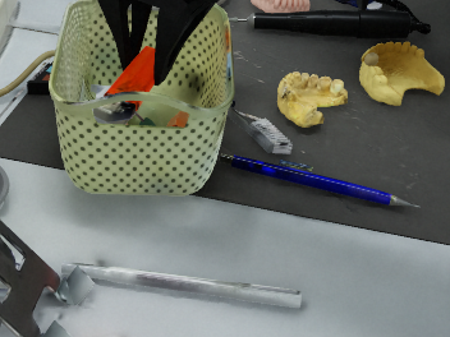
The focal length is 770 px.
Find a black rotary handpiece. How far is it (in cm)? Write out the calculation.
Position in the image: (356, 21)
Edge pixels: (249, 24), (424, 24)
Apparent size = 424 − 249 = 175 px
Physical size ≈ 17.0 cm
Depth = focal length × physical size ÷ apparent size = 770 × 17.0 ÷ 175 = 74.8 cm
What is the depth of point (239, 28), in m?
0.779
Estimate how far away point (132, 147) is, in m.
0.497
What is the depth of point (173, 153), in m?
0.500
